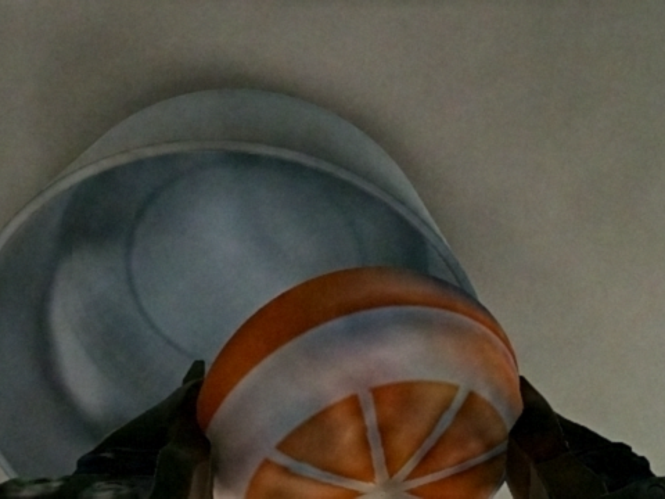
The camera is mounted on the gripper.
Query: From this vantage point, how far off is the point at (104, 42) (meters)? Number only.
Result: 0.201
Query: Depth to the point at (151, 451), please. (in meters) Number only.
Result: 0.129
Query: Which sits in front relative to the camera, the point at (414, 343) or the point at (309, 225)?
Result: point at (414, 343)
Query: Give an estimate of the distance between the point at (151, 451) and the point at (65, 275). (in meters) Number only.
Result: 0.104
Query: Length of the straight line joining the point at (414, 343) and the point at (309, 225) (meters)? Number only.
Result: 0.095
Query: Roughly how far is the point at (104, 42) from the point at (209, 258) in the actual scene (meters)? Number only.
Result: 0.060
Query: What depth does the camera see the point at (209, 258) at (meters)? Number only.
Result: 0.224
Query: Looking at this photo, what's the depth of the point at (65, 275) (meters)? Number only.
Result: 0.221
